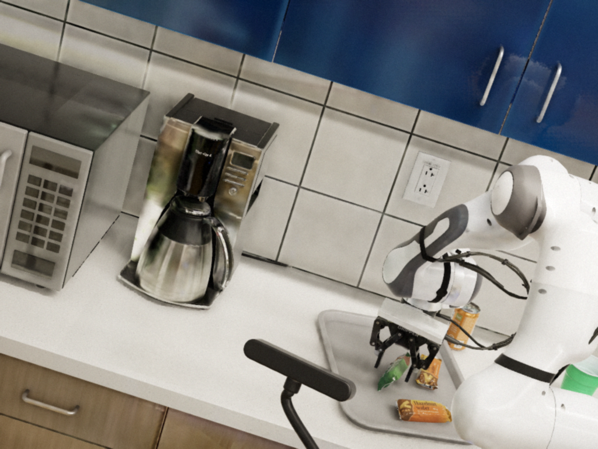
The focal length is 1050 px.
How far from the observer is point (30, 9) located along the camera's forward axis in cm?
232.1

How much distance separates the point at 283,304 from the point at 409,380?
1.090 ft

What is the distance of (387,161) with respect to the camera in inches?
92.56

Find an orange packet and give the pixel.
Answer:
[440,415]

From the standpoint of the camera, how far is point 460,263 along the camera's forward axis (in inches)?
71.21

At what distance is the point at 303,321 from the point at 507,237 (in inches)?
26.31

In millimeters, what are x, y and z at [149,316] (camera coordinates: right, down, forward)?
(-301, 186, 2116)

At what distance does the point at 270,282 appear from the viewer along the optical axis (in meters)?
2.39

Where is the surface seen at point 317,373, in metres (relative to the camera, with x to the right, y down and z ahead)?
(0.027, 0.212, 1.492)

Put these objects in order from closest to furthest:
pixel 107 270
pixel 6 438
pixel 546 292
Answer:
pixel 546 292, pixel 6 438, pixel 107 270

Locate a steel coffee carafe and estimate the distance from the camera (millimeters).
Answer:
[161, 262], 2130 millimeters

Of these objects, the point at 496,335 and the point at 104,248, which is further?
the point at 496,335

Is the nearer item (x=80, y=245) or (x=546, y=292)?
(x=546, y=292)

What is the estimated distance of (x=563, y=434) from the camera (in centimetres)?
145.3

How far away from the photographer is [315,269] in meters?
2.48

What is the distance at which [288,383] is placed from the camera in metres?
1.51

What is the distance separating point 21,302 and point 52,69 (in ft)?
1.76

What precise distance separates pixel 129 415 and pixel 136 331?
0.17 metres

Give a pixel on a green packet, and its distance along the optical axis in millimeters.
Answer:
[387, 379], 2100 millimeters

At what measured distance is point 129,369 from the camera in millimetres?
1936
